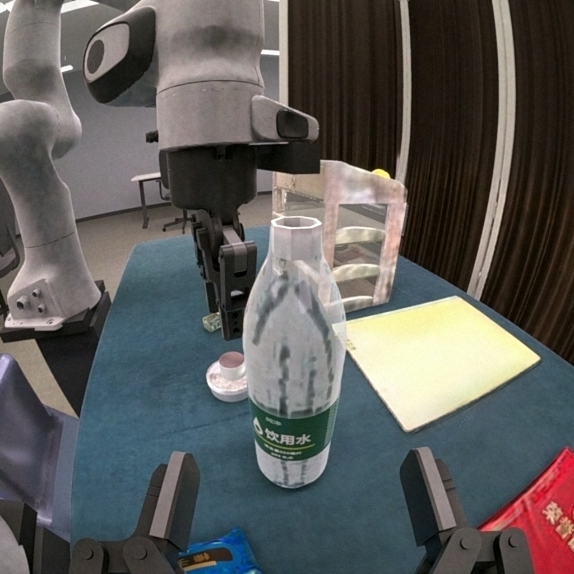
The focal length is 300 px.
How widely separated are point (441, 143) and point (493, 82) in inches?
11.95

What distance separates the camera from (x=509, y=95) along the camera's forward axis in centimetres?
50.1

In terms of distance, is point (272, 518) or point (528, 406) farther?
point (528, 406)

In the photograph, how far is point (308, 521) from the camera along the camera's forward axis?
190 mm

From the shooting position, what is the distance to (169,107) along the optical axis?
171mm

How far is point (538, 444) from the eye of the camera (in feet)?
0.707

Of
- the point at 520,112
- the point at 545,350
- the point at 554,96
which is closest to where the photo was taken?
the point at 545,350

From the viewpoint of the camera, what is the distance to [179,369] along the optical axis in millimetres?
360

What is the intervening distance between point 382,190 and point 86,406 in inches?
19.81

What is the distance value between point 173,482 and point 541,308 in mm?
883

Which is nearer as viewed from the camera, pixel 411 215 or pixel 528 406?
pixel 528 406

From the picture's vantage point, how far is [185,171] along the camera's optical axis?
0.196m

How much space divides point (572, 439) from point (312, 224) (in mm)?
403

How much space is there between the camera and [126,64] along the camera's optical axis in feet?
0.514

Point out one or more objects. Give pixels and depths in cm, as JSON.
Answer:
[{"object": "clear water bottle", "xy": [295, 376], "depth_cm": 14.7}, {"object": "yellow paper folder", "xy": [457, 361], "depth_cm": 35.6}]

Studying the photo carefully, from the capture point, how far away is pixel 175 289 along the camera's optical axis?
0.565 metres

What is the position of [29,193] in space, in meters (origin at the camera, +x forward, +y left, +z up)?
(0.322, 0.402, 0.147)

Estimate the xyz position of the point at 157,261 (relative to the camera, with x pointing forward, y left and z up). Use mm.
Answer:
(704, 331, 65)
